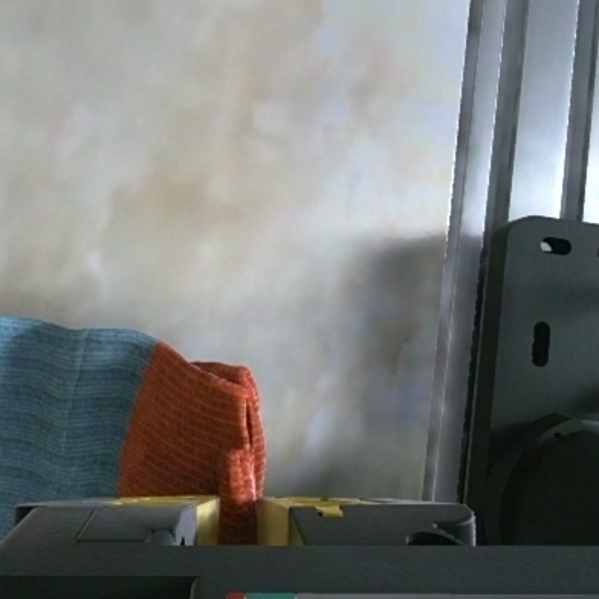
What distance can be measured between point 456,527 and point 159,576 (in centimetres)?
4.1

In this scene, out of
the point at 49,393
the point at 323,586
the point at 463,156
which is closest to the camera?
the point at 323,586

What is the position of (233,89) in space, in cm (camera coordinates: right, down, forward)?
(-2.7, -8.3, 16.8)

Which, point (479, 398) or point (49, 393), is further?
point (479, 398)

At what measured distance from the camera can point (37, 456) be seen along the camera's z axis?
0.139 m

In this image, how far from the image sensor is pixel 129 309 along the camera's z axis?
0.159 metres

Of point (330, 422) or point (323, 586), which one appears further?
point (330, 422)

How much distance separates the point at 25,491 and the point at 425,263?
16.7 centimetres

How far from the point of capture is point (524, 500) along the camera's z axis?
0.152 meters

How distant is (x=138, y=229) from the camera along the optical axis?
161mm

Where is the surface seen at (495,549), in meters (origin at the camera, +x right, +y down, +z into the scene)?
(0.018, 0.024, 0.047)

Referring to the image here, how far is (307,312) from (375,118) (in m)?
0.082

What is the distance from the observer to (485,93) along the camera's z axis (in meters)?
0.187

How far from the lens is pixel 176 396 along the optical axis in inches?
4.79

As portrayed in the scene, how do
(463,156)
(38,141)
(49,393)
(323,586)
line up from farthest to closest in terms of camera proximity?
(463,156)
(38,141)
(49,393)
(323,586)

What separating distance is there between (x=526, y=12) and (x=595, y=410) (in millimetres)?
157

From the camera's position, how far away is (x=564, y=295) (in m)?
0.171

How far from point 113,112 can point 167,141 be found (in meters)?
0.024

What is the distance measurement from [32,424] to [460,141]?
19.5 cm

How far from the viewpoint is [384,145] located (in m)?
0.179

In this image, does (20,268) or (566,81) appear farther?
(566,81)

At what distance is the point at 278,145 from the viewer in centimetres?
17.1

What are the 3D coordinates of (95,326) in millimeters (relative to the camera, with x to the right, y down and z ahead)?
(-78, 10, 157)
